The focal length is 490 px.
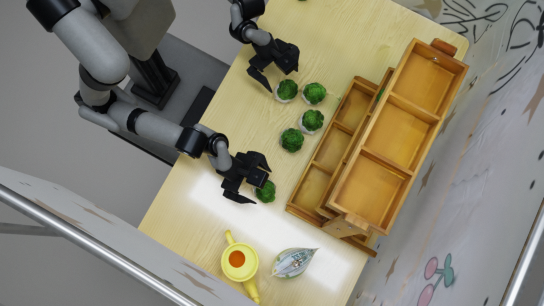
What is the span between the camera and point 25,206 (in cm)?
59.0

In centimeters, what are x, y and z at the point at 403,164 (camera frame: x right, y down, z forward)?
(28.1, 2.4, 104.5)

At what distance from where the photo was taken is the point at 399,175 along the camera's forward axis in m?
1.040

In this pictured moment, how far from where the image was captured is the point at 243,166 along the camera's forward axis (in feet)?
3.989

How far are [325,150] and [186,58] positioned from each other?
889mm

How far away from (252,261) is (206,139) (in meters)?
0.338

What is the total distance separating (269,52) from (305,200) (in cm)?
42.1

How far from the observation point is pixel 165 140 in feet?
3.737

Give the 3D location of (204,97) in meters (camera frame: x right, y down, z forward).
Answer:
(-0.274, -0.224, 1.985)

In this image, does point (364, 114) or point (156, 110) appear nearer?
point (364, 114)

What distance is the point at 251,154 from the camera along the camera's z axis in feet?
4.131

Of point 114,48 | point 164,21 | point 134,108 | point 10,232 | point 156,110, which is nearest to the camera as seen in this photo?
point 114,48

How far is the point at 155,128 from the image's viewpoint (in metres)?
1.145

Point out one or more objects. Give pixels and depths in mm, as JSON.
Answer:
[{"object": "green succulent", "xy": [309, 93], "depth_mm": 1389}, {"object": "yellow watering can", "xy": [241, 256], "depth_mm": 1341}, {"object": "wooden divider rack", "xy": [345, 195], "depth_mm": 1028}]

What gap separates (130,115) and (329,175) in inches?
22.18

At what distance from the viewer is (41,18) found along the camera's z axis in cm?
92.3

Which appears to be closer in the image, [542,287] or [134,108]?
[542,287]

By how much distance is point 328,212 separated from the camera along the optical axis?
114.1 centimetres
